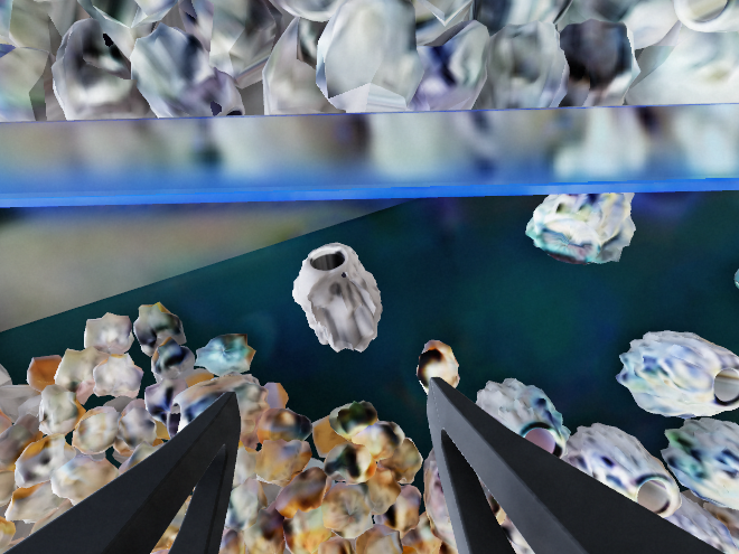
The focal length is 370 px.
Give me the width of the white hollow ornament located at <338, 319>, please. Answer in inches. -> The white hollow ornament located at <338, 319> is approximately 1.4 inches in width.
How far is the white hollow ornament located at <338, 319> from me, looking through this camera? Answer in inches. -> The white hollow ornament located at <338, 319> appears at a camera distance of 6.2 inches.
